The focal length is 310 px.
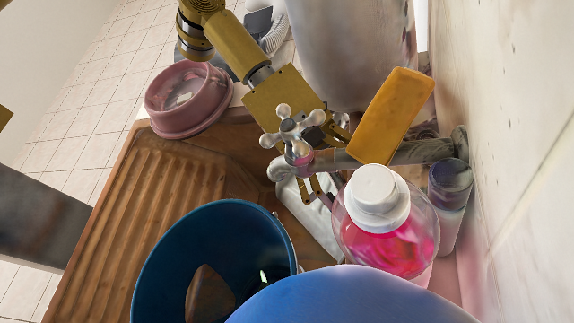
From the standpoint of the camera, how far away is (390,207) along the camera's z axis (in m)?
0.202

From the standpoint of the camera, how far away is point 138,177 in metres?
0.686

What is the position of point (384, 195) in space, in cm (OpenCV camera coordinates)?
(6.0, 2.1, 19.2)

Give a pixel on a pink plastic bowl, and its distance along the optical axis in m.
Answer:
(206, 105), 0.628 m

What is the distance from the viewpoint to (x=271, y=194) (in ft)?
2.843

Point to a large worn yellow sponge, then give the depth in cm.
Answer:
[395, 106], 24.7 cm

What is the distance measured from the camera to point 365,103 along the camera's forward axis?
51.4 cm

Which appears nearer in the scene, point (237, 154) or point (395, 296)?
point (395, 296)

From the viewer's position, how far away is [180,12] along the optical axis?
0.445m

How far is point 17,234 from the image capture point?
571 mm

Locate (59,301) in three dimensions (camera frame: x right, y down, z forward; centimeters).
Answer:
(-39.9, 24.5, 54.9)

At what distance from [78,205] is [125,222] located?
5.31 inches

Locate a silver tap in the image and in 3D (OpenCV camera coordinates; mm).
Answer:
[289, 137], at (2, -21, 270)

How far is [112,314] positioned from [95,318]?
0.089 feet

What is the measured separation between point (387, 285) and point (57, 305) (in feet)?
2.062

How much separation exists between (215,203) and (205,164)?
20.4 centimetres

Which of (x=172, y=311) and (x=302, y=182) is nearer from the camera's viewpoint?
(x=302, y=182)

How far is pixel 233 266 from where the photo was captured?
27.78 inches

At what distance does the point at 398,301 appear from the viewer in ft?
0.447
